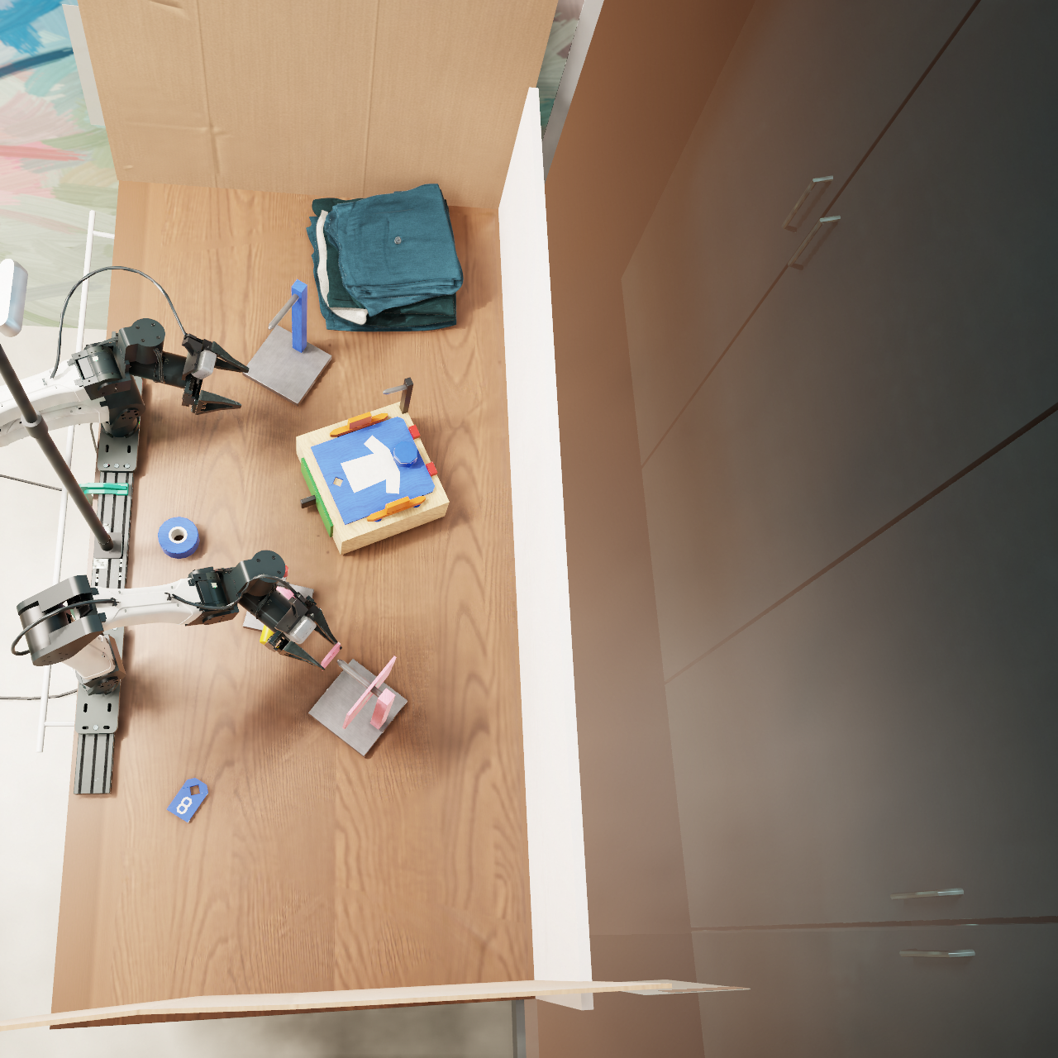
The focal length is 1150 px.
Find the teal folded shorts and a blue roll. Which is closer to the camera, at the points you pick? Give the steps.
Teal folded shorts: pixel (409, 245), depth ~ 236.0 cm
Blue roll: pixel (169, 527), depth ~ 214.5 cm
Depths: 214.5 < 236.0
Closer: blue roll
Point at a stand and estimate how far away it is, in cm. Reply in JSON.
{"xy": [297, 359], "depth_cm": 232.9}
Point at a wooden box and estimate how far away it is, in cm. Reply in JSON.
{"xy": [355, 532], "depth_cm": 216.1}
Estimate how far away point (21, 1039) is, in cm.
249.6
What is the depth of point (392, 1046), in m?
2.63
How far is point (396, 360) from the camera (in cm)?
238.6
